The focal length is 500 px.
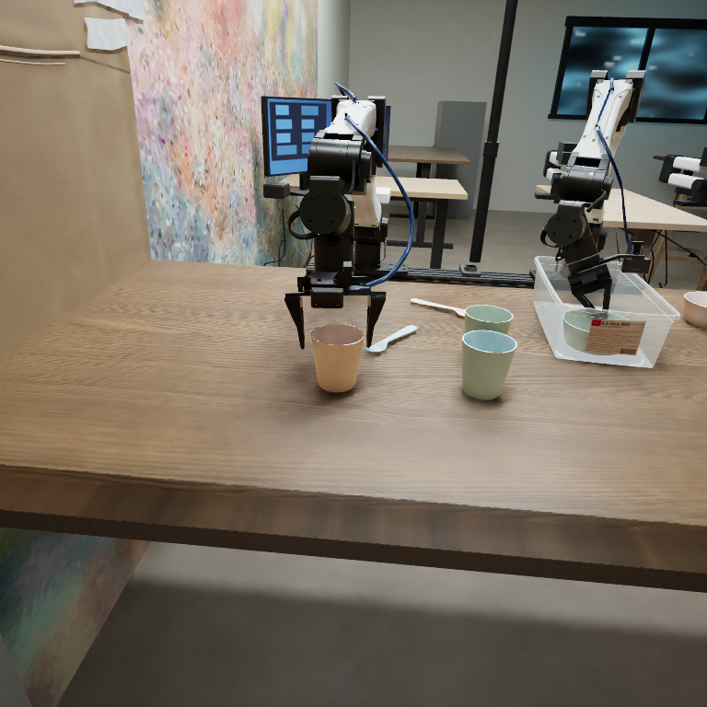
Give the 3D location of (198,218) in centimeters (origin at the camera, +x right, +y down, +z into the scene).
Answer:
(-50.3, -43.7, 162.4)

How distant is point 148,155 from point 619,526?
50.85 inches

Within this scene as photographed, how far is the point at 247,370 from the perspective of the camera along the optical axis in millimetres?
786

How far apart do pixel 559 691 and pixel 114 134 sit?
1553 millimetres

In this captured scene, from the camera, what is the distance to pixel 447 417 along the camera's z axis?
685 mm

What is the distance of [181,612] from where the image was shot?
4.067ft

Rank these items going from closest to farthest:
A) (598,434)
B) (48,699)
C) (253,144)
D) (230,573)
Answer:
(598,434) → (48,699) → (230,573) → (253,144)

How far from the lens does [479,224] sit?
1.16m

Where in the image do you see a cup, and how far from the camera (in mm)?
[491, 353], 679 mm

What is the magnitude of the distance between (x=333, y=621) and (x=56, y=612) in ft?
2.00

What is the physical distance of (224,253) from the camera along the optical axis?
1.90 metres

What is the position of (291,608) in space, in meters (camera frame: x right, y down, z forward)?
(-0.156, 0.642, 1.258)

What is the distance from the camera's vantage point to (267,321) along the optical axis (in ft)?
3.16

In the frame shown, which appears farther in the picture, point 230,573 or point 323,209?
point 230,573

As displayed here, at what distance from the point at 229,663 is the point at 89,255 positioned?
3.100ft

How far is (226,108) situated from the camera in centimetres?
181.1

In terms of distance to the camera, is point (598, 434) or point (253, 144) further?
point (253, 144)

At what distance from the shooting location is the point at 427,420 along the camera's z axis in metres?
0.68
